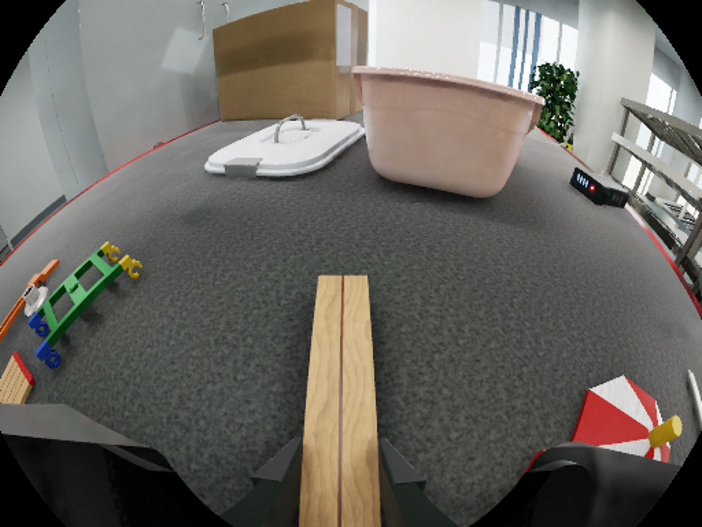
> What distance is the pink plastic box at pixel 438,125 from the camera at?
Depth: 243 mm.
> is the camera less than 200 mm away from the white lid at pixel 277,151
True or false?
False
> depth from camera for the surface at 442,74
I'd estimate 196 mm.
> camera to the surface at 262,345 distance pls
155 mm, roughly.
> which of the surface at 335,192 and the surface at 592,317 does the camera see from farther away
I think the surface at 335,192.
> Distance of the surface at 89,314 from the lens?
Close to 159 mm.
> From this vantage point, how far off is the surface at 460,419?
119 mm or so.
